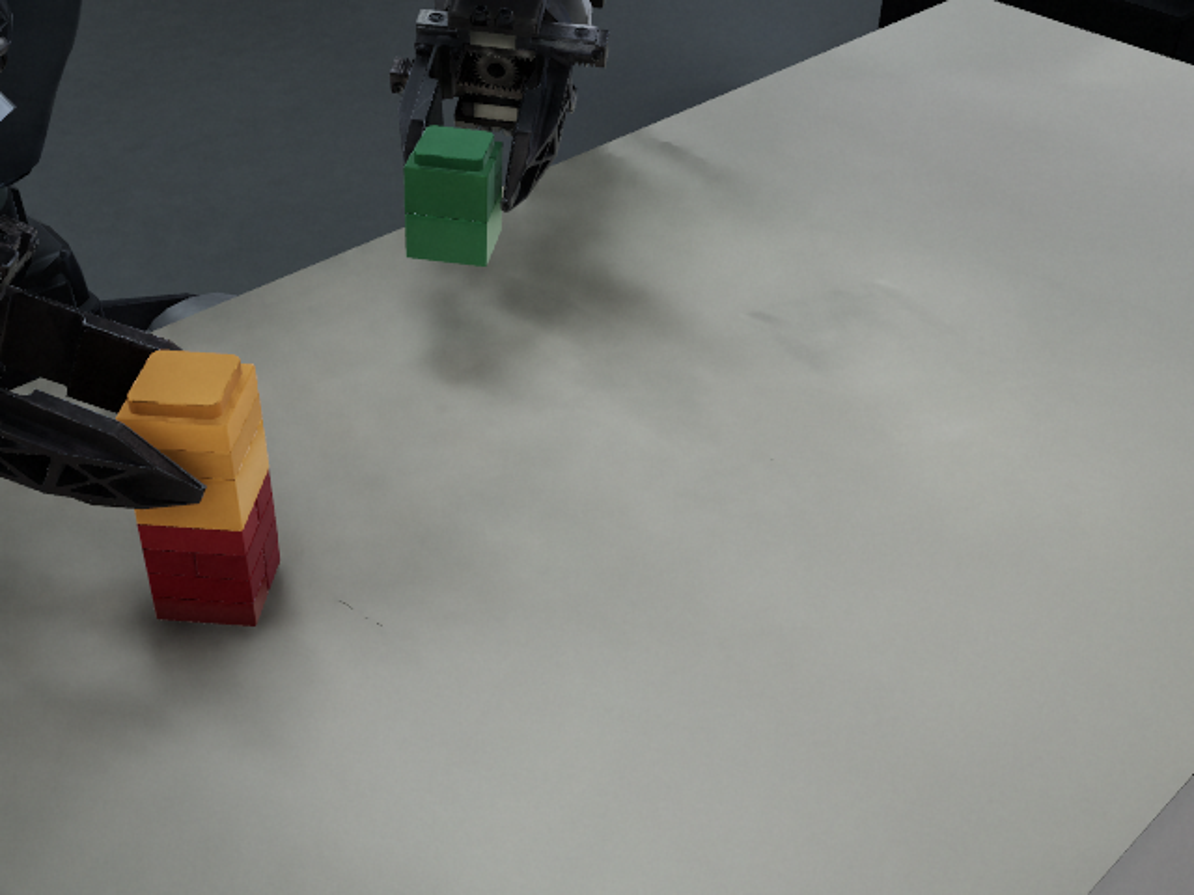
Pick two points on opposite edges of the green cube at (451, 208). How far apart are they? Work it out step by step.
Real size ≈ 5.1 cm
Endpoints: (451, 262), (453, 129)
Apparent size = √((453 - 451)² + (262 - 129)²) = 133 px
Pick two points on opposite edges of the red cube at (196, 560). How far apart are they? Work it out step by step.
Real size ≈ 4.2 cm
Endpoints: (147, 571), (277, 544)
Apparent size = √((277 - 147)² + (571 - 544)²) = 133 px
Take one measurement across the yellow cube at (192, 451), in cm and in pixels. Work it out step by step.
Real size ≈ 5.1 cm
Endpoints: (192, 352), (192, 527)
Apparent size = 527 - 352 = 175 px
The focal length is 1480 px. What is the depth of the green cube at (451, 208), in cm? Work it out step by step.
Depth = focal length × real size / apparent size = 1480 × 5.1 / 133 = 56.8 cm
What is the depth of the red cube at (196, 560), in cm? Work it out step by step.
Depth = focal length × real size / apparent size = 1480 × 4.2 / 133 = 46.7 cm
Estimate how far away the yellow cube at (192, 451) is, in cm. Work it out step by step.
Depth = focal length × real size / apparent size = 1480 × 5.1 / 175 = 43.1 cm
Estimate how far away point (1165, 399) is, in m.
0.57
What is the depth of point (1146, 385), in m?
0.58
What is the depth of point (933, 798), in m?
0.41
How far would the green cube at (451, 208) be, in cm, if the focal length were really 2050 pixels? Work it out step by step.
Depth = focal length × real size / apparent size = 2050 × 5.1 / 133 = 78.6 cm
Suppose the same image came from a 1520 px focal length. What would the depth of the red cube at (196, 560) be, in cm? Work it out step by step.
Depth = focal length × real size / apparent size = 1520 × 4.2 / 133 = 48.0 cm
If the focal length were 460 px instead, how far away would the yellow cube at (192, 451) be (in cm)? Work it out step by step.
Depth = focal length × real size / apparent size = 460 × 5.1 / 175 = 13.4 cm
